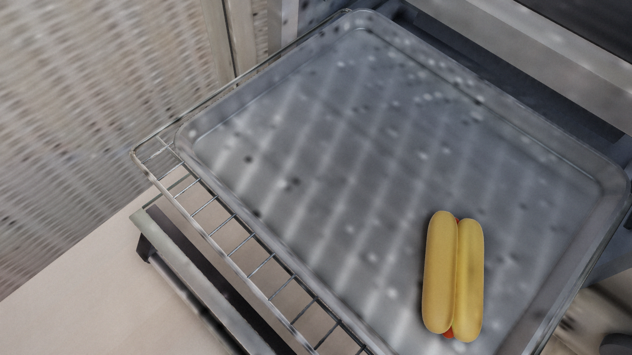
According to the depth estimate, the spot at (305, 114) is 290 millimetres from the camera.
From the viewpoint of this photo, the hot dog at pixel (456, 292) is 214 millimetres away.
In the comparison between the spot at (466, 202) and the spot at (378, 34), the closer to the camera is the spot at (466, 202).
